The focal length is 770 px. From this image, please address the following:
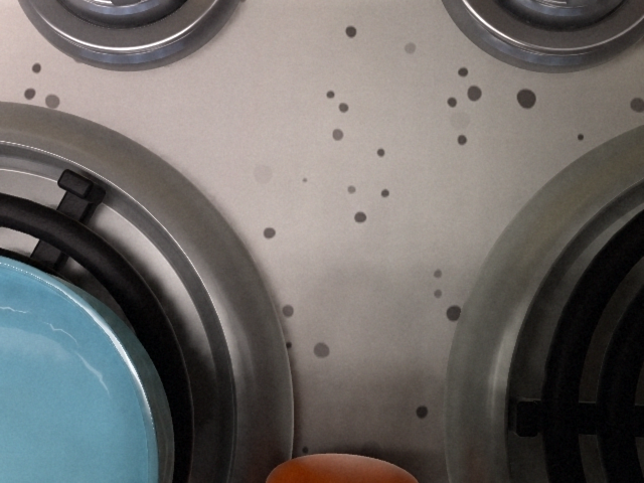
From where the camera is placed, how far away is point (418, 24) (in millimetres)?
176

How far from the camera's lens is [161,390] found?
14.0cm

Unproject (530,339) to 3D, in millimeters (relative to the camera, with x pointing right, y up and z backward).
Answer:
(45, -21, -165)

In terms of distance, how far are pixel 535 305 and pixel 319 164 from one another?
0.056 metres

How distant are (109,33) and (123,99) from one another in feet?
0.048

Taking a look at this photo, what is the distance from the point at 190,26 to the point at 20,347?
3.03 inches

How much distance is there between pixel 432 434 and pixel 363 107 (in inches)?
2.91

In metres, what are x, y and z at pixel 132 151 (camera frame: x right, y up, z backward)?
(-0.041, 0.019, -0.166)

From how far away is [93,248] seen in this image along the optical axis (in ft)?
0.508

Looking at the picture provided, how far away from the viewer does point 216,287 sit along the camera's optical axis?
159 mm

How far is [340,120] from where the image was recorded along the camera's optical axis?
175 millimetres

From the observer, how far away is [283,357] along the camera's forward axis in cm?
16.4

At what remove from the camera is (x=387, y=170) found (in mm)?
173

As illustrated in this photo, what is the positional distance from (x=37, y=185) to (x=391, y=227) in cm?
7.9

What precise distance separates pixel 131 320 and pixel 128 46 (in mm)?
61

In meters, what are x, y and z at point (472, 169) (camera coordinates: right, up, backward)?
(0.034, 0.016, -0.173)

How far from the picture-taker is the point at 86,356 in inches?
5.78

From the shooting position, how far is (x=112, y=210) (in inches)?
6.65
